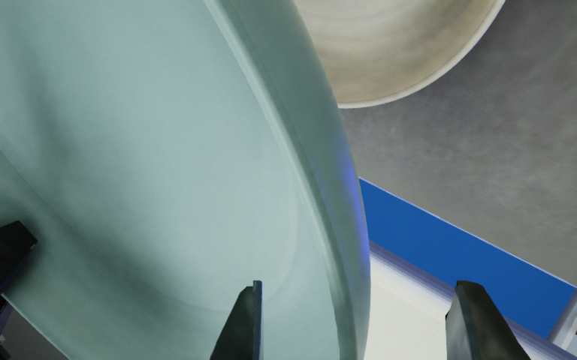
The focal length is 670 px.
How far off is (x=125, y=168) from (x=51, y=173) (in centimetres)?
4.6

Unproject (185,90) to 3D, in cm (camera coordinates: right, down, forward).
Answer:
(-1.9, -1.7, 12.5)

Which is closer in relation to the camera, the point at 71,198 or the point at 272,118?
the point at 272,118

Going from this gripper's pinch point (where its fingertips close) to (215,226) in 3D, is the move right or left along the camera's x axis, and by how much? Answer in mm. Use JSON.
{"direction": "left", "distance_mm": 27}

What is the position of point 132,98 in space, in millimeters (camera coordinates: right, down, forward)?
(-32, -17, 139)

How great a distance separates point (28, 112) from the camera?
0.181 meters

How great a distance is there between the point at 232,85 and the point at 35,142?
98mm

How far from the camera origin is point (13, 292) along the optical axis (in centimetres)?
22.3

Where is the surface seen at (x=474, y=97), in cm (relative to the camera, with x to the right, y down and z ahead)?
(7.2, -3.2, 25.8)

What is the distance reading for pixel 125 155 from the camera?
0.517ft

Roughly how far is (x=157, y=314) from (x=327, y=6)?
5.64 inches

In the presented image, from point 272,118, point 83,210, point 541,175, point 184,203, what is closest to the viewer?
point 272,118

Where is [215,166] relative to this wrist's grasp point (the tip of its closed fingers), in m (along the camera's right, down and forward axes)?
(-0.026, -0.024, 0.021)

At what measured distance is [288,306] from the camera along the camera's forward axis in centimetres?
14.8

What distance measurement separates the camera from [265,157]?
12.1 centimetres

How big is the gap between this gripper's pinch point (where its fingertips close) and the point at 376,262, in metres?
0.254

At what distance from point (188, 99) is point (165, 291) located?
84mm

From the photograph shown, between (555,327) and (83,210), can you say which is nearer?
(83,210)

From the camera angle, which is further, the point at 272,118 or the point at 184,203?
the point at 184,203

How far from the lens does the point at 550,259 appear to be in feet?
0.921

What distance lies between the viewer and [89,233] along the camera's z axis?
0.206 m

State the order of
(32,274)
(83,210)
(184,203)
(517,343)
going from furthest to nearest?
(32,274), (83,210), (184,203), (517,343)

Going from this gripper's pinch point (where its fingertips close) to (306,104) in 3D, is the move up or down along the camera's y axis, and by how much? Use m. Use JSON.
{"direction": "up", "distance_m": 0.030}

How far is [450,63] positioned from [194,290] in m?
0.111

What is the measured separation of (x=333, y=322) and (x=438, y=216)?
0.622 ft

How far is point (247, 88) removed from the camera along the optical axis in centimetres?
11.3

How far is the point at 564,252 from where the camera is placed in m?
0.274
